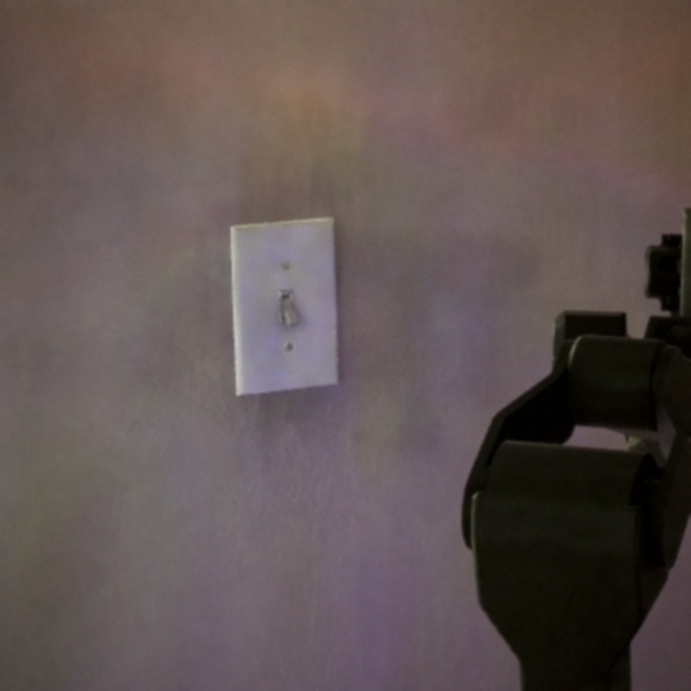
What's the camera depth reading for the surface at x=495, y=522?
Along the camera's viewing axis, the surface at x=495, y=522 is 0.83 meters out.
Is the light switch at x=300, y=254 more than 3.5 meters from where the picture was taken? (yes/no)
No
closest to cam between the surface at x=656, y=340 and the surface at x=269, y=375?
Of the surface at x=269, y=375 and the surface at x=656, y=340, the one nearer the lens is the surface at x=656, y=340.
What's the depth to the surface at x=296, y=301?
The surface at x=296, y=301 is at a depth of 1.54 meters.
How far back from the lens is the surface at x=552, y=493?
In this image, the depth of the surface at x=552, y=493 is roughly 0.83 meters.
Give me the range from the camera to the surface at x=602, y=595.
Measured from the camera, the surface at x=602, y=595 is 0.83 meters away.
I want to know how far the surface at x=335, y=332 is from the camera.
The estimated depth of the surface at x=335, y=332 from the camera is 1.56 meters.
